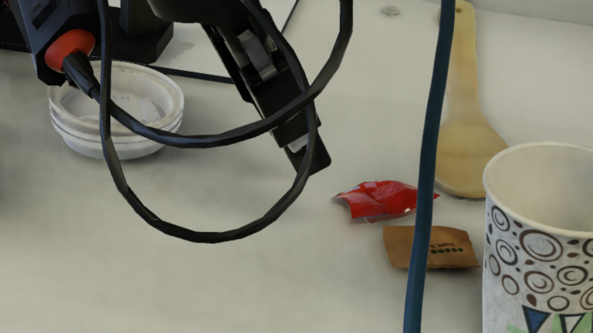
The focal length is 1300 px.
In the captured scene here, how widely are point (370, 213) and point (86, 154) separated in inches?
7.80

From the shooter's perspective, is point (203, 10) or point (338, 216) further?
point (338, 216)

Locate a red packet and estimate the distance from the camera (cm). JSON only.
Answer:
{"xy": [391, 205], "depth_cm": 83.7}

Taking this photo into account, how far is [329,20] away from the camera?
3.556 ft

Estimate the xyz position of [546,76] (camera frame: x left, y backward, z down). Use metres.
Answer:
(-0.196, -1.023, -0.071)

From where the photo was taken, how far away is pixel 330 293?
76.8 centimetres

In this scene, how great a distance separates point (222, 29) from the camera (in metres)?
0.69

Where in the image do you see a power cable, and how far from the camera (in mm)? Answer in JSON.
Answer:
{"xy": [421, 207], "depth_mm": 691}

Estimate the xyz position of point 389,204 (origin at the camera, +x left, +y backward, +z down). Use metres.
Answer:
(-0.060, -0.837, 0.025)

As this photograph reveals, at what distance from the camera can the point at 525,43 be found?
1071mm

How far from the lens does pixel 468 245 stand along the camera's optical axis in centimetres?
81.2

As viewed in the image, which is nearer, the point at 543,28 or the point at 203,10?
the point at 203,10

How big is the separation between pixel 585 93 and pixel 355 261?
301 mm

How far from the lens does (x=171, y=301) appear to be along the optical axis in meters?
0.75

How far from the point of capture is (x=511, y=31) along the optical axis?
108.8 cm

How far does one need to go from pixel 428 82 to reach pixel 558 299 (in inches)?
14.33

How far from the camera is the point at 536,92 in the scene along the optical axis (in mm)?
1000

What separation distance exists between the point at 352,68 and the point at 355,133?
10.1cm

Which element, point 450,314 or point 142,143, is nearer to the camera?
point 450,314
